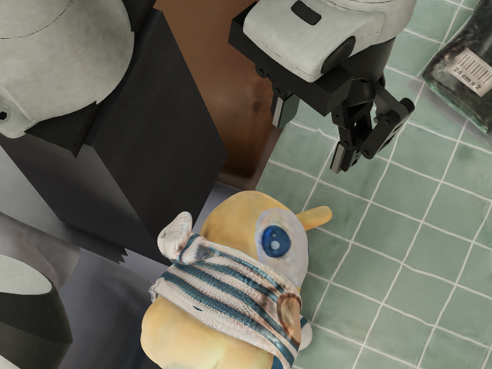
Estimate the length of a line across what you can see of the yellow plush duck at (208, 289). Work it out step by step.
Physical span ≈ 11.7 cm
Endpoints: (157, 280), (302, 306)
Span in pixels = √((302 − 157)² + (306 − 280)²) = 147 px
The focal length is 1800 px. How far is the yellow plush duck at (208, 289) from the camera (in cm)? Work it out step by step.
Distance = focal length × physical span ÷ span in pixels = 1800 × 11.7 ÷ 147 = 143.3 cm
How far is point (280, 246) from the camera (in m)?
1.433
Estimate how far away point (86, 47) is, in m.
1.521
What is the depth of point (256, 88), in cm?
213.7
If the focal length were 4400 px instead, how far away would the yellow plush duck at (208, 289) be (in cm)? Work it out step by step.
Distance = focal length × physical span ÷ span in pixels = 4400 × 11.7 ÷ 147 = 350.2 cm
